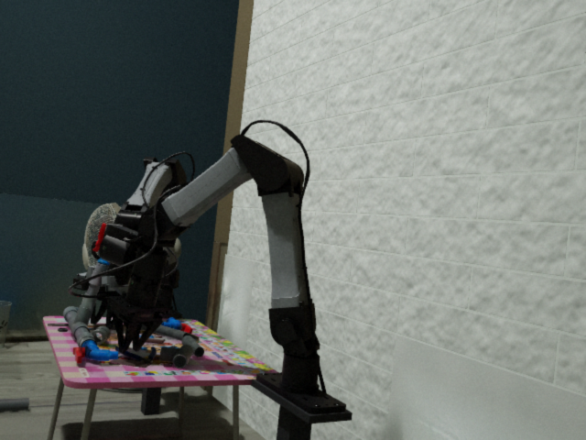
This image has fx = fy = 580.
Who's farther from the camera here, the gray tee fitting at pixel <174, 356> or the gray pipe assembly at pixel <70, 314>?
the gray pipe assembly
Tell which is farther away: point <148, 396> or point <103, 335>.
point <148, 396>
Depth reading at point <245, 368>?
~1139 mm
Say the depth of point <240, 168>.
~1025 mm
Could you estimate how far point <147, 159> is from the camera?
~1576 mm
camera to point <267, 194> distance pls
~1003 mm
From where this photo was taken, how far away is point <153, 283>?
~1104 mm
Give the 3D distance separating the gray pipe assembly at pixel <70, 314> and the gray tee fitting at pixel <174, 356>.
~347 mm
